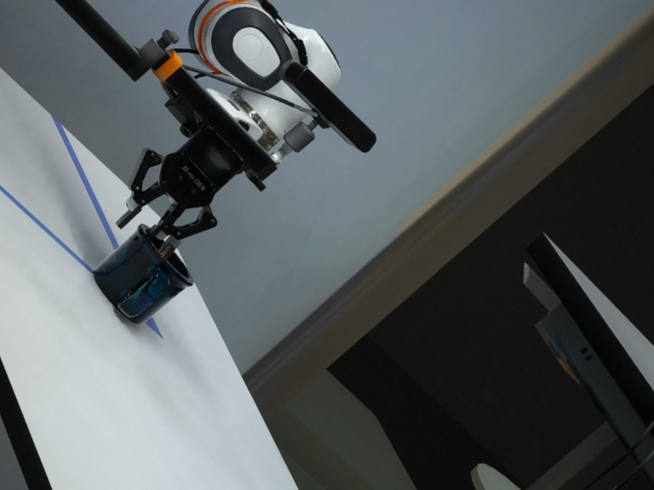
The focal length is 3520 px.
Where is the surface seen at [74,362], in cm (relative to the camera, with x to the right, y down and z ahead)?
(-29.5, 13.8, 410.8)

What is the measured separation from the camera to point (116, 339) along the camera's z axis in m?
4.39

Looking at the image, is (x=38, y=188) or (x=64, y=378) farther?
(x=38, y=188)

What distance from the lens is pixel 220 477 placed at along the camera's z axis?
4.32 m

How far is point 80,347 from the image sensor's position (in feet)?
13.76

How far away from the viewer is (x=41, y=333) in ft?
13.37

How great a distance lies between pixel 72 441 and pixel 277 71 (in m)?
0.84

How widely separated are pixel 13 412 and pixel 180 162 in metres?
0.85

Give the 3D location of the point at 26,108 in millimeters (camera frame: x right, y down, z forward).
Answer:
(-430, -196, 5034)

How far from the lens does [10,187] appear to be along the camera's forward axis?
4.54 meters

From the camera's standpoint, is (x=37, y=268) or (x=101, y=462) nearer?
(x=101, y=462)

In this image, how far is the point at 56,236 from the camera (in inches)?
179.28

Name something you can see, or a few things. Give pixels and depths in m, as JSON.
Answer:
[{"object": "dark mug", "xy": [133, 289], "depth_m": 4.517}]

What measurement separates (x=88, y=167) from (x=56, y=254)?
2.129 feet

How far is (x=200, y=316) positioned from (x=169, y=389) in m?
0.54

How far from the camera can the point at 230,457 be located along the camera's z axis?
444.9cm

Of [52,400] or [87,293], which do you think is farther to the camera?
[87,293]

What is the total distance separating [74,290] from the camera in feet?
14.44
